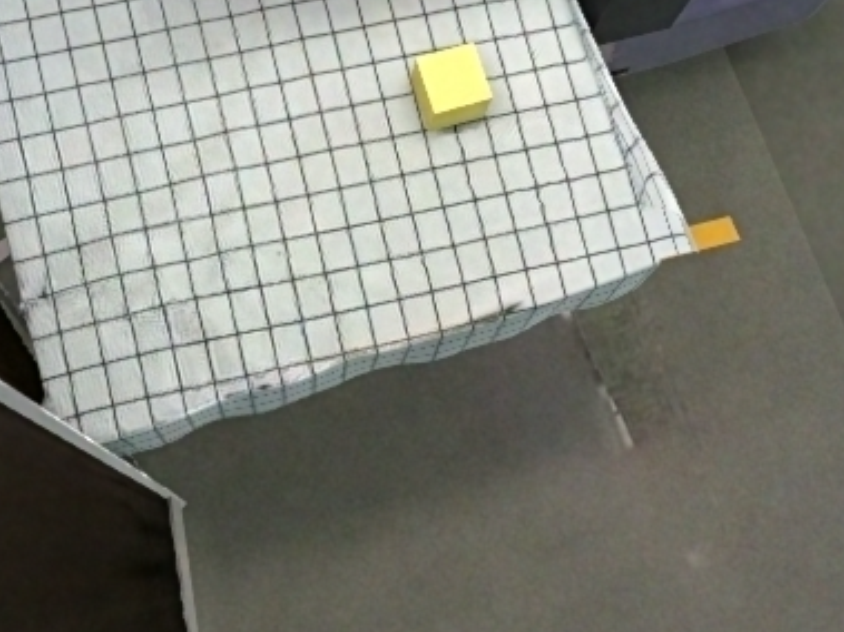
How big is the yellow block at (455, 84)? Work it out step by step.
Actual size ≈ 8.6 cm
Edges: (416, 98), (485, 75)
Size in pixels = sqrt((485 - 416)^2 + (98 - 75)^2) = 73 px
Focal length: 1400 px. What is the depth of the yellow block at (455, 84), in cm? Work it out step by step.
Depth = focal length * actual size / size in pixels = 1400 * 8.6 / 73 = 164.9 cm
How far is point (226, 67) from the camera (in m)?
1.64
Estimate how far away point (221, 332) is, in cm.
154.1
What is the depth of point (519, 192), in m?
1.64
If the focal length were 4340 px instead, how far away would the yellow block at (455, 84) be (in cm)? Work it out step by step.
Depth = focal length * actual size / size in pixels = 4340 * 8.6 / 73 = 511.3 cm
